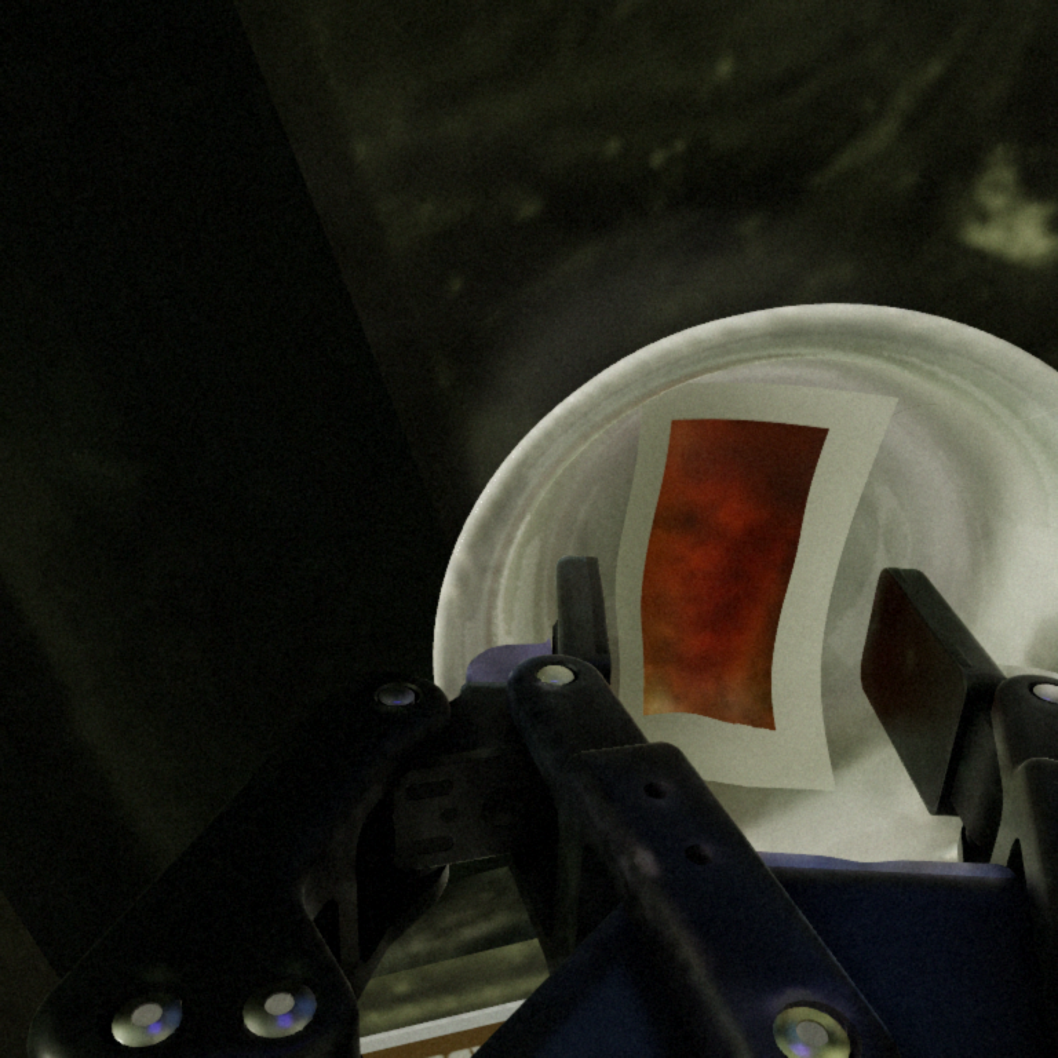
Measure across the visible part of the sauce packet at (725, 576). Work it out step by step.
True size ≈ 4.3 cm
Edge pixels: (617, 559), (830, 593)
Size in pixels = √((830 − 617)² + (593 − 559)²) = 216 px
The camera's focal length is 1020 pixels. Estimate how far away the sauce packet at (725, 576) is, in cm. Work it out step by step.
Distance = focal length × true size ÷ size in pixels = 1020 × 4.3 ÷ 216 = 20.3 cm
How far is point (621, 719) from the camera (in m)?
0.113
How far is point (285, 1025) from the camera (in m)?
0.075
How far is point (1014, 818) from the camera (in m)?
0.103
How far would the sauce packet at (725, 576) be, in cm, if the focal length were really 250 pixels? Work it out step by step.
Distance = focal length × true size ÷ size in pixels = 250 × 4.3 ÷ 216 = 5.0 cm
